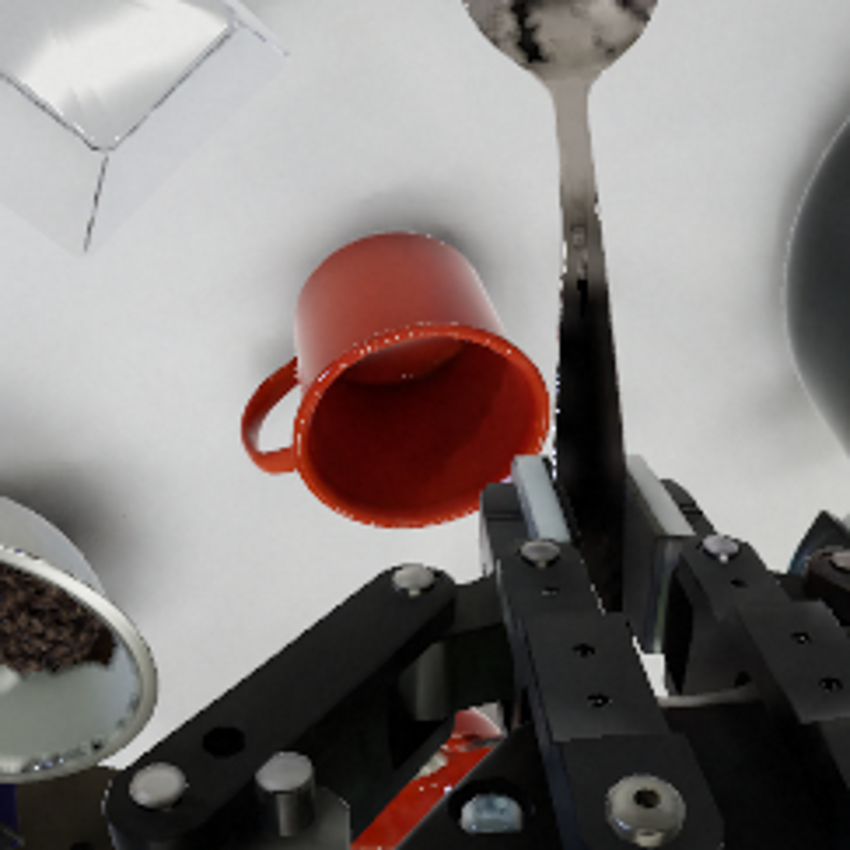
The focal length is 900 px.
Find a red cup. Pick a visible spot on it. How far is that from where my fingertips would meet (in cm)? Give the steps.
Where the fingertips would meet: pixel (571, 500), depth ≈ 17.0 cm
Red cup: pixel (376, 313), depth ≈ 29.5 cm
Ahead = object depth - fingertip depth = 29.5 - 17.0 = 12.5 cm
Right of the fingertips ≈ -4.1 cm
Down from the fingertips ≈ -6.5 cm
Distance = √(ahead² + right² + down²) = √(12.5² + (-4.1)² + (-6.5)²) = 14.7 cm
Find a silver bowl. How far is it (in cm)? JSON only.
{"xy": [71, 729], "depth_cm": 44.0}
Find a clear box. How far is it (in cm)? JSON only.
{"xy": [15, 92], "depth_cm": 26.7}
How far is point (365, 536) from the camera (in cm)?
46.2
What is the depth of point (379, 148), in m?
0.313
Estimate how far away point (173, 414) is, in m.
0.385
